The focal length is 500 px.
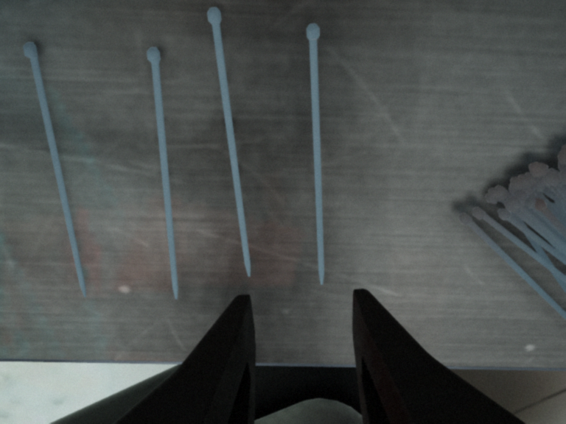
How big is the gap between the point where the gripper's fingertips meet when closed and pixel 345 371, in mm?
223

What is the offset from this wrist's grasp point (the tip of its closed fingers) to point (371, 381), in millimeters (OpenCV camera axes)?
(13, 11, -14)

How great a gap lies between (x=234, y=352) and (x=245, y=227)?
0.13m

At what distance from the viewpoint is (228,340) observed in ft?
0.28

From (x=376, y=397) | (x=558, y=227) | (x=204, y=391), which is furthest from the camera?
(x=558, y=227)

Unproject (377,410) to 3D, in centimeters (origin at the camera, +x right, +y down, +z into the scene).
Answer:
(1.8, 3.9, 9.7)

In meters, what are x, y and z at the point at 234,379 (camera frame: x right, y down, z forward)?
(-0.008, 0.029, 0.085)

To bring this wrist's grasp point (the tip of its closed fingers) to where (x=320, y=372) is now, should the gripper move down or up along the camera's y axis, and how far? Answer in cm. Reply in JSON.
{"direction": "down", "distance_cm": 7.9}

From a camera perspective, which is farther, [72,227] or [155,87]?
[72,227]

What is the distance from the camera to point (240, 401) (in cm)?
10.0

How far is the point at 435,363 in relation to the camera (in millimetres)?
74

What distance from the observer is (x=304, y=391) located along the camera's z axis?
0.32m

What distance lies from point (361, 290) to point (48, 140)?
14.2 centimetres

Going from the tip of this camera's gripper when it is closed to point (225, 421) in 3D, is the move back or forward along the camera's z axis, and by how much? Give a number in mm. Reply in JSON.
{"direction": "back", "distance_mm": 37}

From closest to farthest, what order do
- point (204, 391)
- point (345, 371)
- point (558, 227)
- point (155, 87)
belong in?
point (204, 391) → point (155, 87) → point (558, 227) → point (345, 371)

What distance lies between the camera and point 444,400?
2.54 inches

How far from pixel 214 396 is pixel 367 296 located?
1.73 inches

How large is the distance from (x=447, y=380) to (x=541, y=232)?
165mm

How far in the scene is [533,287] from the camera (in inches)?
9.01

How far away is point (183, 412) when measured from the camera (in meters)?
0.07

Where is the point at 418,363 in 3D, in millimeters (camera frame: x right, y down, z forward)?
(20, 23, 75)

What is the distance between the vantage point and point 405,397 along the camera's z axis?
0.216ft

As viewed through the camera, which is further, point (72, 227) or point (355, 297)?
point (72, 227)

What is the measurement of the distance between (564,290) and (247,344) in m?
0.19

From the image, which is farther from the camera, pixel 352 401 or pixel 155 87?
pixel 352 401

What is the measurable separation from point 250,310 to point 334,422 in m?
0.21

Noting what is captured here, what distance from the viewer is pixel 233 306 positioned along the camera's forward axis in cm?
10.3
